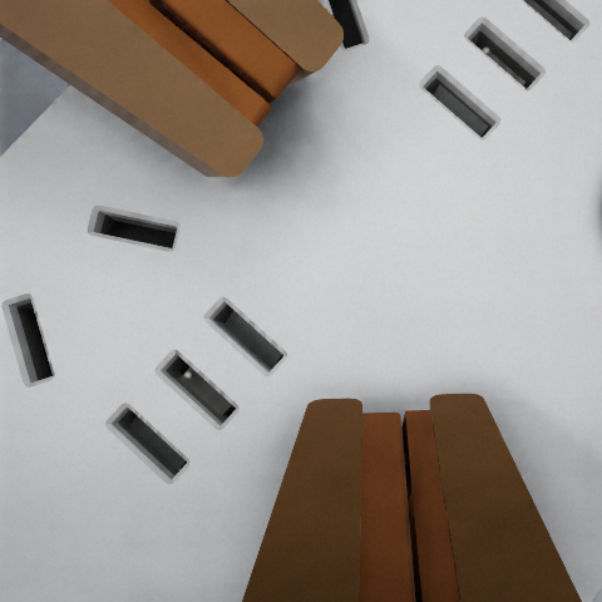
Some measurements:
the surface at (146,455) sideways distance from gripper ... left by 22mm
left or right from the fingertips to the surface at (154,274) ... left
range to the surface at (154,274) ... 73mm
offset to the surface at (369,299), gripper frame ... left by 2mm, up by 11mm, forward by 11mm
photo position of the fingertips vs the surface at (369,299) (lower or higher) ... lower
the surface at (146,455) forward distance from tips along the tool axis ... 6mm
